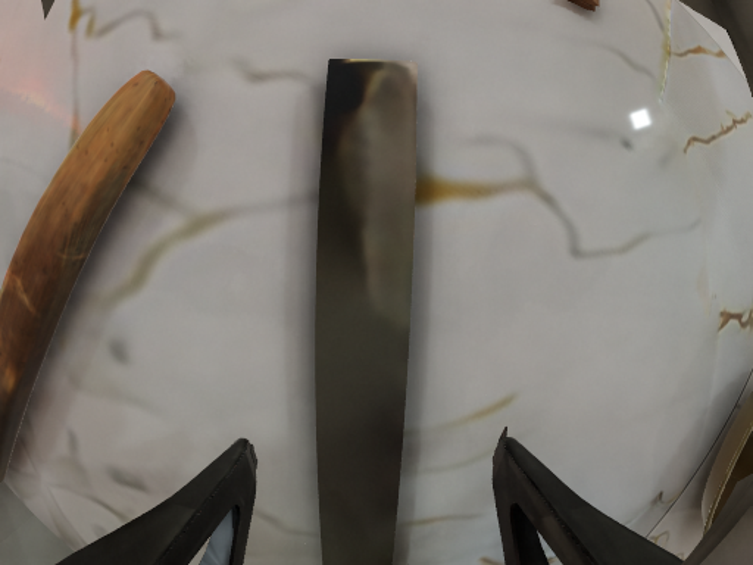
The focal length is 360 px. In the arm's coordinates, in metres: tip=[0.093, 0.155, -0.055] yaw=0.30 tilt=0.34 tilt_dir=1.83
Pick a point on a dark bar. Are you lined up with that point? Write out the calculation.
Dark bar: at (387, 102)
Spot straight below the gripper: (374, 407)
Error right in the picture ≈ 0.003 m
Error up in the picture ≈ 0.113 m
Picture right, in the arm's axes = (cos(yaw), sin(yaw)) = (cos(0.30), sin(0.30)) = (0.955, 0.296)
Picture up, in the arm's axes = (-sin(yaw), cos(yaw)) = (-0.296, 0.955)
Move = error right · picture right + error up · picture up = 0.003 · (0.955, 0.296) + 0.113 · (-0.296, 0.955) = (-0.031, 0.109) m
Target = tip + move = (0.093, 0.155) + (-0.031, 0.109) = (0.062, 0.264) m
Distance to move = √((-0.031)² + 0.109²) = 0.113 m
Lined up (within 0.02 m)? 0.113 ≥ 0.02, so no
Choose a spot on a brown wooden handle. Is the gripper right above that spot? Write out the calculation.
Brown wooden handle: at (128, 133)
Spot straight below the gripper: (374, 407)
Error right in the picture ≈ -0.100 m
Error up in the picture ≈ 0.105 m
Picture right, in the arm's axes = (cos(yaw), sin(yaw)) = (cos(0.30), sin(0.30)) = (0.955, 0.296)
Picture up, in the arm's axes = (-sin(yaw), cos(yaw)) = (-0.296, 0.955)
Move = error right · picture right + error up · picture up = -0.100 · (0.955, 0.296) + 0.105 · (-0.296, 0.955) = (-0.127, 0.071) m
Target = tip + move = (0.093, 0.155) + (-0.127, 0.071) = (-0.034, 0.226) m
Distance to move = √((-0.127)² + 0.071²) = 0.145 m
Lined up (within 0.02 m)? 0.145 ≥ 0.02, so no
